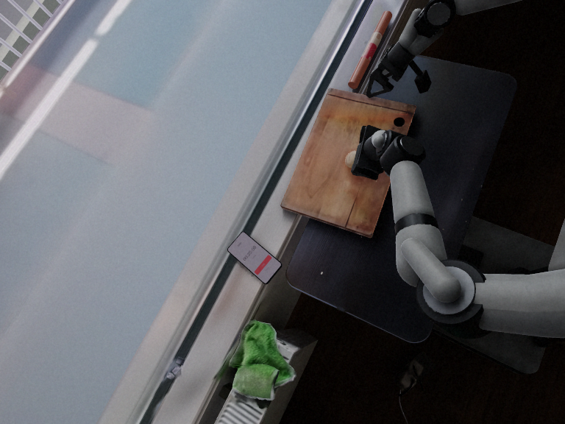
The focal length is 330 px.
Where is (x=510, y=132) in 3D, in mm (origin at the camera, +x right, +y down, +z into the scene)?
(1083, -375, 1586)

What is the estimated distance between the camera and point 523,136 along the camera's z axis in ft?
5.15

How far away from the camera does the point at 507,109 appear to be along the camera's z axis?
36.00 inches

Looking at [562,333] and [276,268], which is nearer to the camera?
[562,333]

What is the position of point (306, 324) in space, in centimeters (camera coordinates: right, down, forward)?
(10.8, 50.5, 150.7)

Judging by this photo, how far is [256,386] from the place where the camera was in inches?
31.64

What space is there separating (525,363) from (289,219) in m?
0.97

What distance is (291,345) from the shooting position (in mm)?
919

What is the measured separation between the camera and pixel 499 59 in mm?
1711

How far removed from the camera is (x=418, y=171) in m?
0.57

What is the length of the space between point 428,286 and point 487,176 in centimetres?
138.7

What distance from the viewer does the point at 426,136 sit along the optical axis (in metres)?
0.94

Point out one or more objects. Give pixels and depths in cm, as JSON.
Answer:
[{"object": "green cloth", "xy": [253, 367], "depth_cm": 81.1}, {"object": "wooden rolling pin", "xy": [360, 71], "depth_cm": 101.1}, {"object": "smartphone", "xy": [263, 269], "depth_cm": 90.6}]

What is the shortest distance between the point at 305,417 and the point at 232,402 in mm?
722

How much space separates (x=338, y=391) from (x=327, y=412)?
0.09 metres

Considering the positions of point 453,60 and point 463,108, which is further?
point 453,60

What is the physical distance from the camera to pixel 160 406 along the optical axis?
85.5 centimetres

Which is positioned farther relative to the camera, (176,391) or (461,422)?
(461,422)
